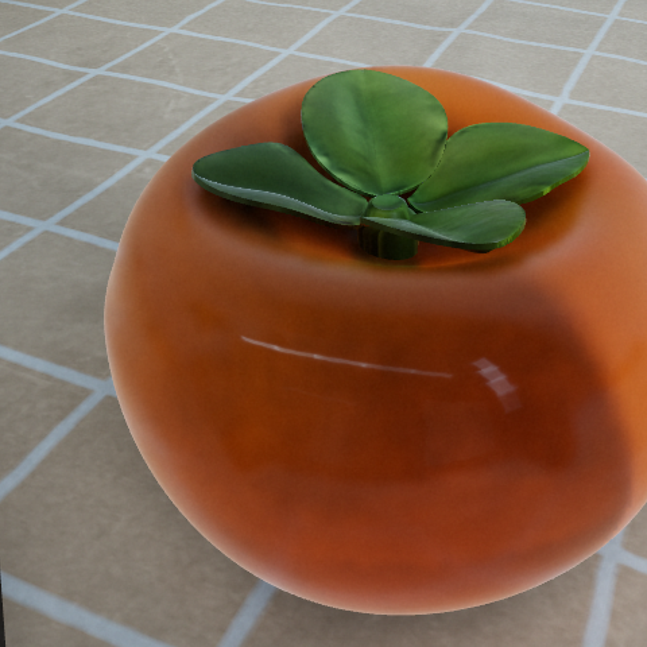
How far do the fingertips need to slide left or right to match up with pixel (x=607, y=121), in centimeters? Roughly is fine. 6 right
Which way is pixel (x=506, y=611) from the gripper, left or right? right
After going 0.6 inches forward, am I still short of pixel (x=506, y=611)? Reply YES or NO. YES
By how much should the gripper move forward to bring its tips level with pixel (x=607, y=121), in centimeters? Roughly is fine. 17
